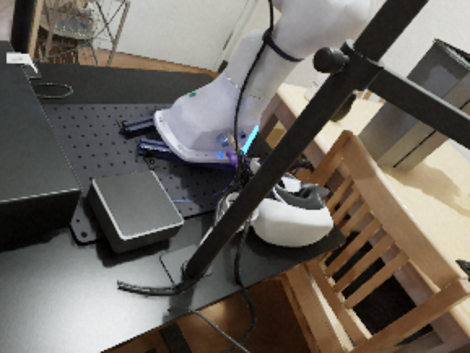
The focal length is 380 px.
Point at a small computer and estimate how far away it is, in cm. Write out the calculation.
Position in the image: (135, 200)
Edge pixels: (119, 174), (152, 243)
Span in the image = sqrt((152 - 119)**2 + (243 - 174)**2) = 76 px
Physical span ~ 12.5 cm
Depth = focal length * physical span / span in the image = 380 * 12.5 / 76 = 62.5 cm
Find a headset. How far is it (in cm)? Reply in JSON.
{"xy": [304, 223], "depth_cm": 68.5}
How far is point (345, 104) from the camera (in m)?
1.191
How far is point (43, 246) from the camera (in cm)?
53.0
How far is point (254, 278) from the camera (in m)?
0.654
